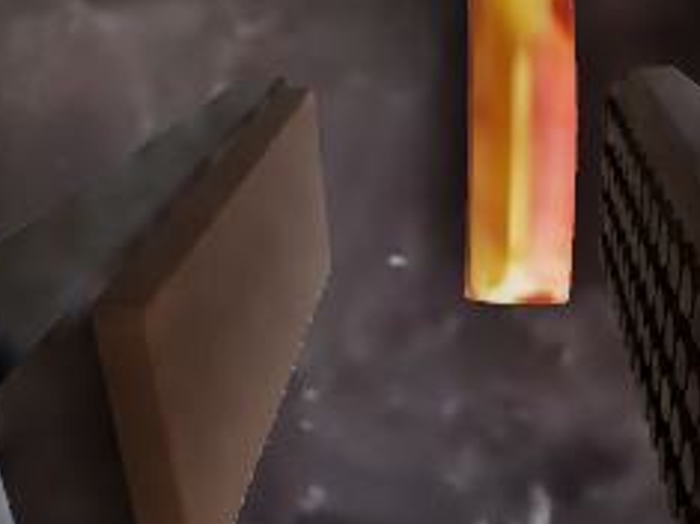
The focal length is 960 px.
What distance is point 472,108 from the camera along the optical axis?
179 millimetres

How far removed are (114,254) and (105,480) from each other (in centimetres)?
1.3

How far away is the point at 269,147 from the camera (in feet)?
0.263

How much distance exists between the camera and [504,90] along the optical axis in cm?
17.2

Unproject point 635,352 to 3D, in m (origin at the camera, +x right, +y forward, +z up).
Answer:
(0.023, 0.076, -0.007)

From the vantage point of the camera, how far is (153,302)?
0.172 ft

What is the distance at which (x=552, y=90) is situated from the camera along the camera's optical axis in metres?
0.171

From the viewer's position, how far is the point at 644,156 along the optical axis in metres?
0.075

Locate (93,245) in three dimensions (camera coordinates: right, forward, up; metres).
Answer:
(-0.014, 0.058, 0.001)

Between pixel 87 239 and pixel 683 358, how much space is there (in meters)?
0.036

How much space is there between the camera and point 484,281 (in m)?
0.176

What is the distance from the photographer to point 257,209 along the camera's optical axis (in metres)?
0.075

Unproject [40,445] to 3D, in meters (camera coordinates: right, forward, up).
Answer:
(-0.014, 0.046, -0.008)

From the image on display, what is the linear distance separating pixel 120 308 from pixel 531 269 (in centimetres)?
12.8

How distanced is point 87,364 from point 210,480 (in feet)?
0.044

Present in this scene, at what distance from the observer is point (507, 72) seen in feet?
0.562
